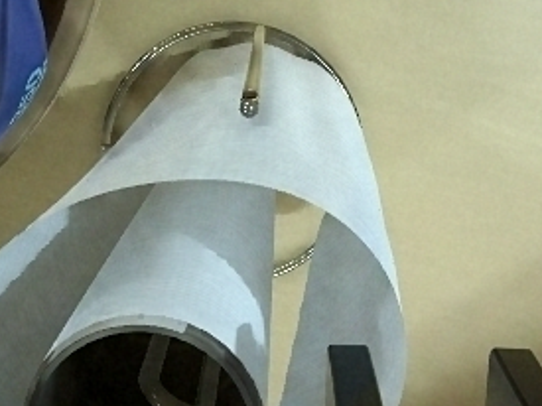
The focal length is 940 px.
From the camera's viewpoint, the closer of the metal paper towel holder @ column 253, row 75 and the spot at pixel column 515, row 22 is the metal paper towel holder @ column 253, row 75.
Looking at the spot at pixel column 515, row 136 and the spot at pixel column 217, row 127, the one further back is the spot at pixel column 515, row 136.
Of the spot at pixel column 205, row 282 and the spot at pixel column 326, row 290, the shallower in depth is the spot at pixel column 205, row 282.
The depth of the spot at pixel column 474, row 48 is 443 millimeters.
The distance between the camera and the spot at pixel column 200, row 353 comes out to 271 millimeters.
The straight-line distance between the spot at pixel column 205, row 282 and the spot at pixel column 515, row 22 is 289 millimeters.
